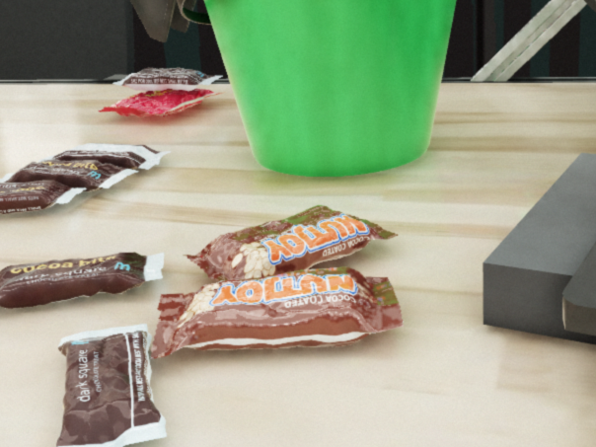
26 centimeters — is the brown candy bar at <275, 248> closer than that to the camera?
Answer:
No.
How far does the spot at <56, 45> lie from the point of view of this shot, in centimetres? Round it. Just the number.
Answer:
205
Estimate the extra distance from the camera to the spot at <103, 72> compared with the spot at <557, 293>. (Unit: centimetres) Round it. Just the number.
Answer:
170
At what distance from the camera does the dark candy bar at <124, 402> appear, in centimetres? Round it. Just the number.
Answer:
29
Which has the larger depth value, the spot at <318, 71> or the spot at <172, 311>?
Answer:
spot at <318, 71>
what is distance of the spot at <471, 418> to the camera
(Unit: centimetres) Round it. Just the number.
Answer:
28
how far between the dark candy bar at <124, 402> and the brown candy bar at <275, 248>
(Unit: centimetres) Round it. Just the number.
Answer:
11
